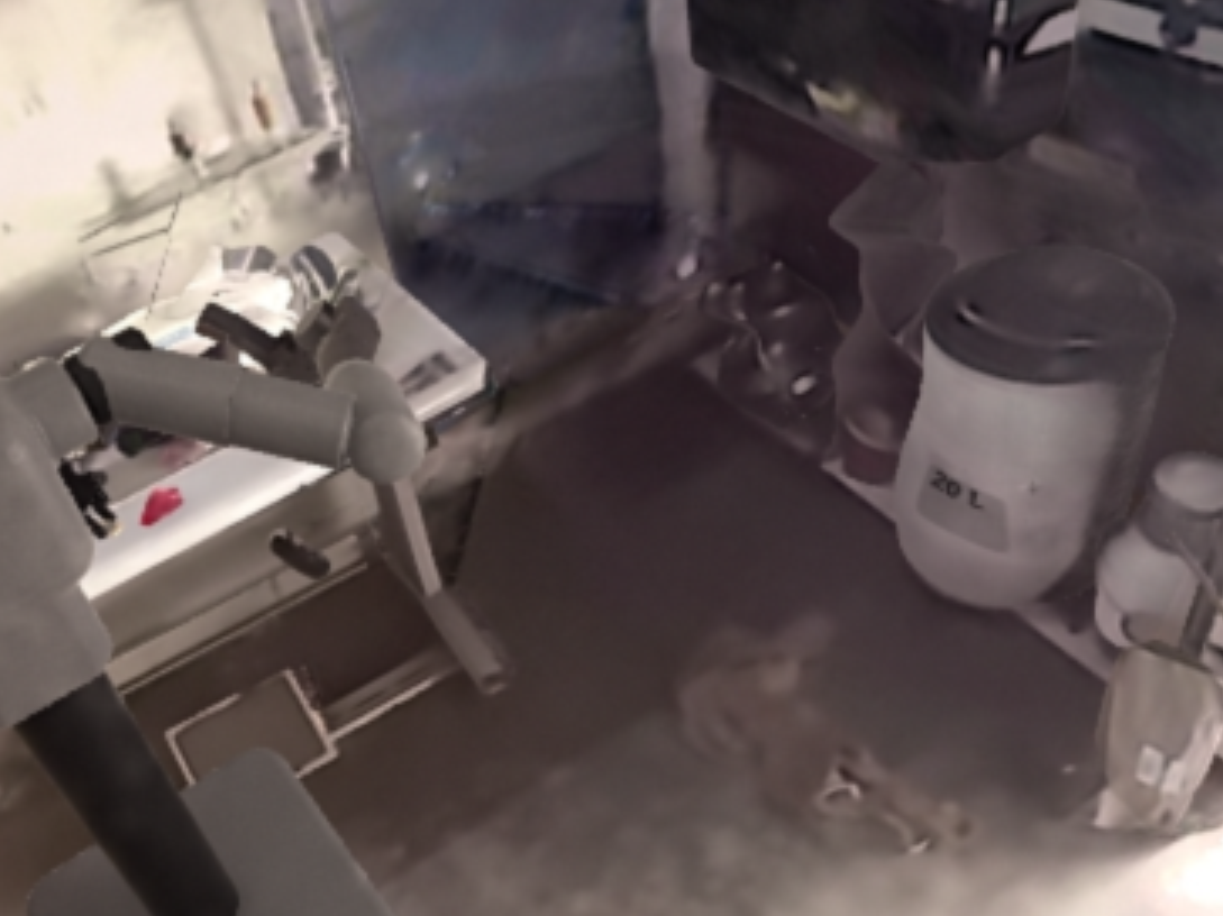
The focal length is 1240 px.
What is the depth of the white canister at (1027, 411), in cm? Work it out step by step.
Actual span ≈ 63.1 cm
Edge pixels: (985, 602), (1064, 246)
Span in the image = √((1064 − 985)² + (602 − 246)²) = 365 px
Depth = focal length × actual span / span in the image = 1240 × 63.1 / 365 = 214.4 cm
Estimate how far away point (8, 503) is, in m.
1.25
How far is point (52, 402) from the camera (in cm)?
129.2
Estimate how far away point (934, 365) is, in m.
2.03
